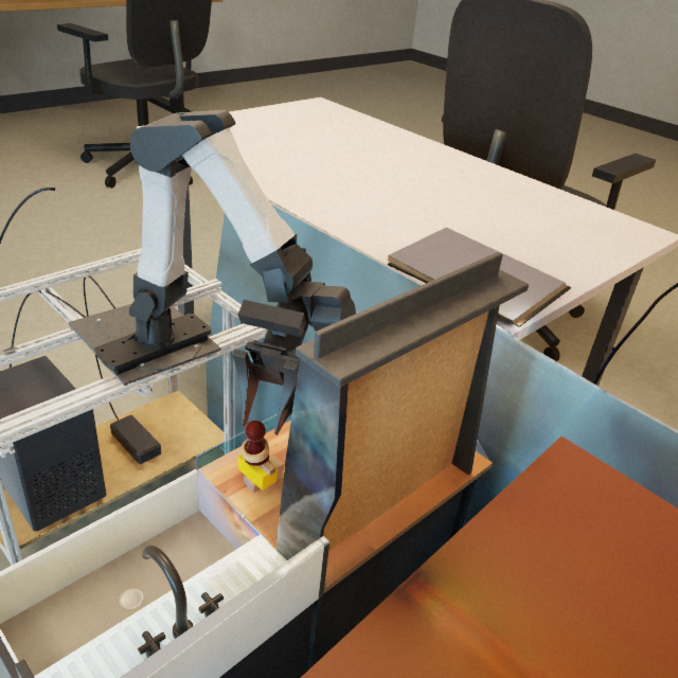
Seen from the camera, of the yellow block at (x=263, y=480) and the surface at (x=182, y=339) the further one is the surface at (x=182, y=339).
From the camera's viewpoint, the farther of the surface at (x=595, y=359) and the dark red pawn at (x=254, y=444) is the surface at (x=595, y=359).
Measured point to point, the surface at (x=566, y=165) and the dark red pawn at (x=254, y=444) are 135.8 cm apart.
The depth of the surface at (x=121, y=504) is 168.9 cm.
